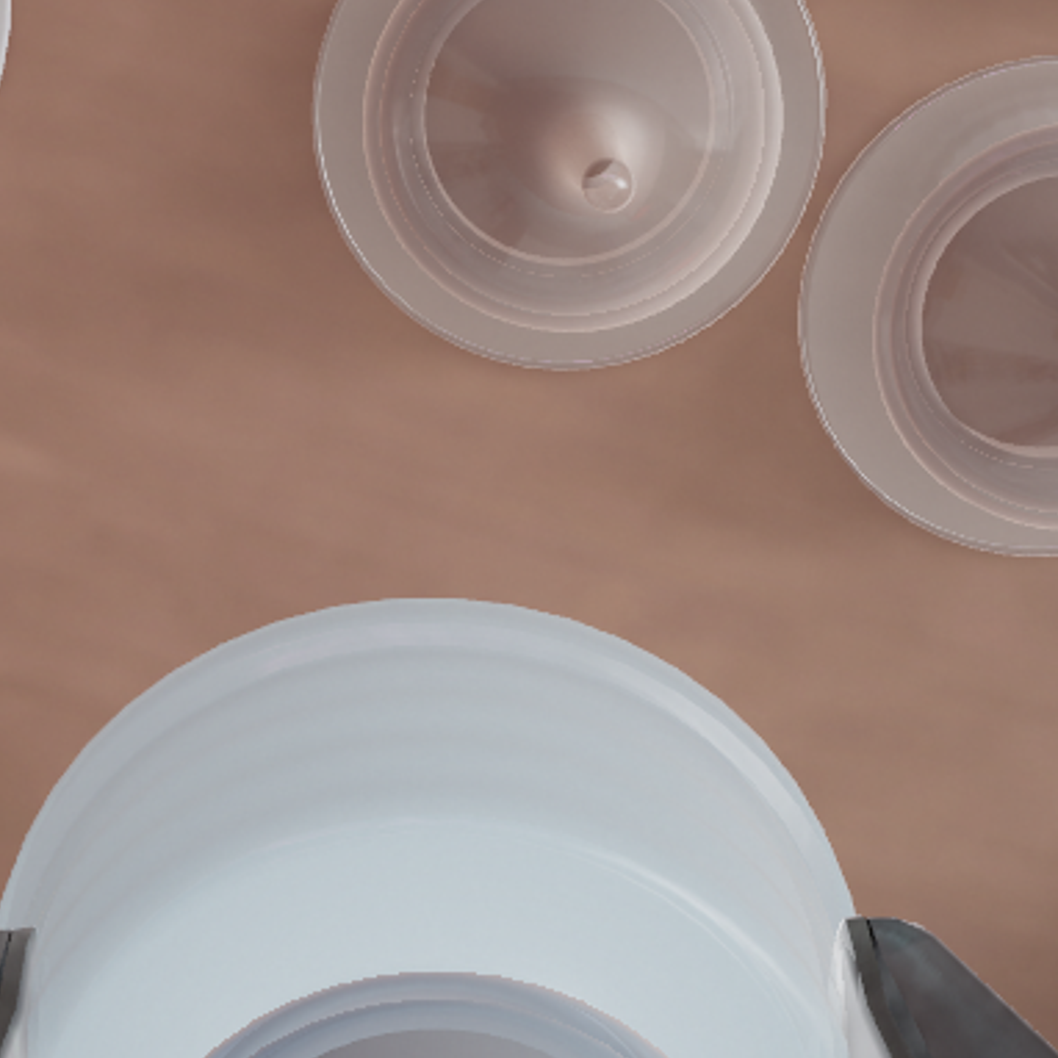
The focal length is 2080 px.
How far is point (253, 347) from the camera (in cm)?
14.9
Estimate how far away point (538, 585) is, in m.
0.152
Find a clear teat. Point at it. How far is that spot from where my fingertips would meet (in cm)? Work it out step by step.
Where the fingertips would meet: at (428, 1043), depth ≈ 9.8 cm
Clear teat: at (505, 62), depth ≈ 12.3 cm
Forward = object depth − fingertip depth = 12.3 − 9.8 = 2.5 cm
Right of the fingertips ≈ 0.5 cm
Down from the fingertips ≈ -5.1 cm
Distance = √(forward² + right² + down²) = √(2.5² + 0.5² + (-5.1)²) = 5.7 cm
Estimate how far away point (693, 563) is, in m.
0.151
